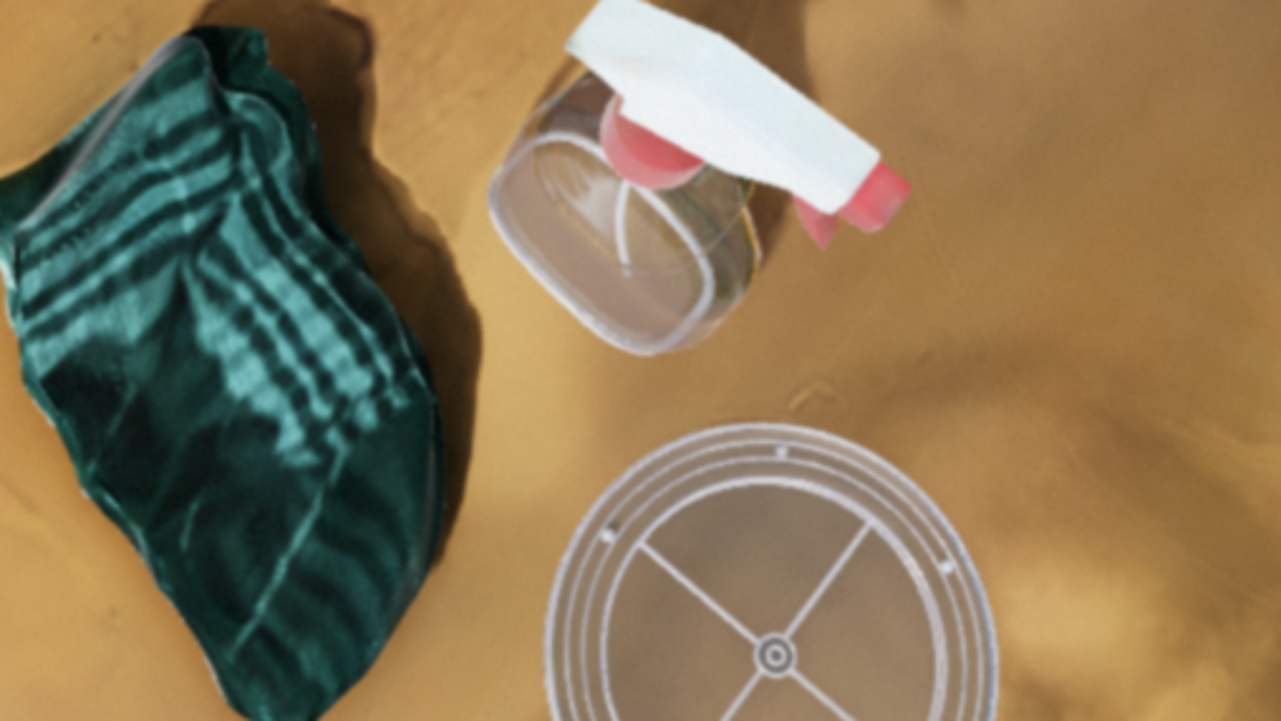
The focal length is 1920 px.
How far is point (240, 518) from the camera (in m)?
0.660
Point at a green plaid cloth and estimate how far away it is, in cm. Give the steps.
Location: (119, 253)
Edges: (99, 106), (368, 672)
Size in pixels = sqrt((368 - 99)^2 + (672 - 106)^2) = 627 px
Real size: about 22.0 cm
Depth = focal length * real size / size in pixels = 1920 * 22.0 / 627 = 67.4 cm
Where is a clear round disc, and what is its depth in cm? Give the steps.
Location: (810, 676)
Edges: (545, 621), (993, 621)
Size in pixels = 993 - 545 = 448 px
Real size: about 16.5 cm
Depth = focal length * real size / size in pixels = 1920 * 16.5 / 448 = 70.7 cm
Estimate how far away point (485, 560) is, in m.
0.697
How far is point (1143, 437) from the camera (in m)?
0.731
